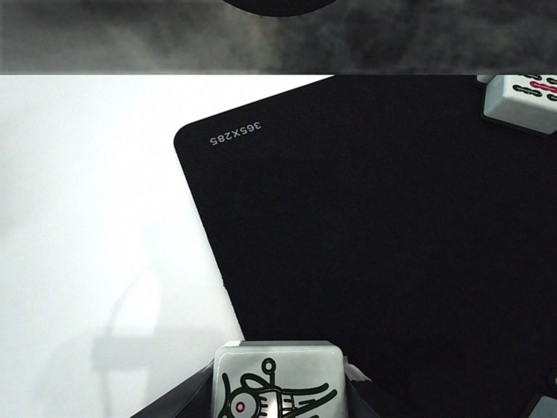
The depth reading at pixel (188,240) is 13.9 centimetres.
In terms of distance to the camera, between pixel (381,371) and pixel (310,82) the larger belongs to pixel (310,82).
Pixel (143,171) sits 15.6 centimetres from the camera.
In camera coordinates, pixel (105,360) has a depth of 11.6 centimetres.
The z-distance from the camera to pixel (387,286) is 12.5 centimetres.
